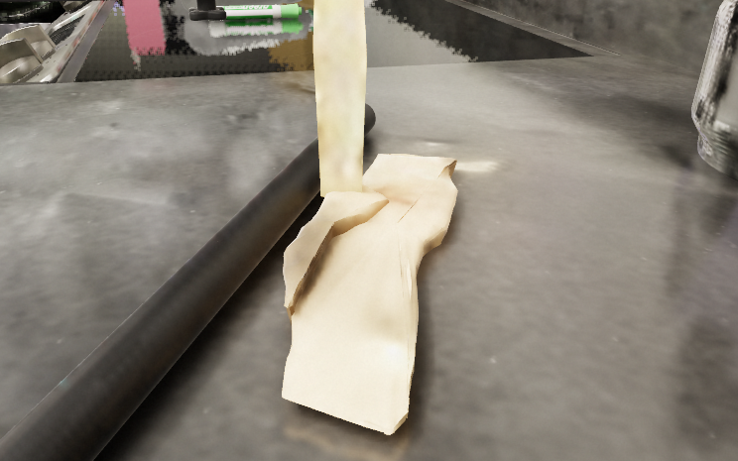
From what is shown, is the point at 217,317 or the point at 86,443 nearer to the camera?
the point at 86,443

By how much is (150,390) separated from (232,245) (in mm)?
70

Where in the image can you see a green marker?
(247, 12)

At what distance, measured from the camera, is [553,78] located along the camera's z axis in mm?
568

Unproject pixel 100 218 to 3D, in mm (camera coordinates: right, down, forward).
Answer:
(-131, -6, 308)

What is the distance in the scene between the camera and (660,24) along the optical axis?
63.8 cm

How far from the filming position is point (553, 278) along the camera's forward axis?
0.266 metres

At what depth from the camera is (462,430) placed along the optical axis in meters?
0.188

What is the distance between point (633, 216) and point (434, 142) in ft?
0.459

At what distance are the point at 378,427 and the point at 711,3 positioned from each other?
564 millimetres

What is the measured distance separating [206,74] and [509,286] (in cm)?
41.0

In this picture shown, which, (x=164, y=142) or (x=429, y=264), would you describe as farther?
(x=164, y=142)

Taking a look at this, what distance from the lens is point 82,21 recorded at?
0.828 metres

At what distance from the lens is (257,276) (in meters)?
0.263

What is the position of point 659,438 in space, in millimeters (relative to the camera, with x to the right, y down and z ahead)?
(85, 61, 186)

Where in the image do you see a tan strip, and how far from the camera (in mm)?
(413,200), 303 mm

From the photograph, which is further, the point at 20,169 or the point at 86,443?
the point at 20,169

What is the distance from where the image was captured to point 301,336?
0.698 ft

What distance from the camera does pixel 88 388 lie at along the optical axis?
172 mm

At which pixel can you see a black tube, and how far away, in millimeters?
(168, 327), 201 millimeters
